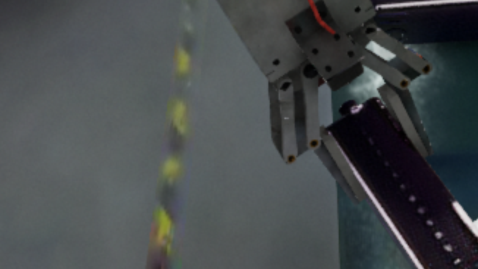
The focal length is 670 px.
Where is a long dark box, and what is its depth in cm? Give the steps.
Position in the image: (398, 199)
Edges: (380, 221), (441, 179)
Apparent size = √((441 - 380)² + (221 - 179)²) = 74 px
Real size ≈ 5.2 cm
Depth = focal length · real size / apparent size = 670 · 5.2 / 74 = 47.1 cm
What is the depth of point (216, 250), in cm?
146.8
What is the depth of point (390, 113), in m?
0.487
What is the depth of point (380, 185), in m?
0.465
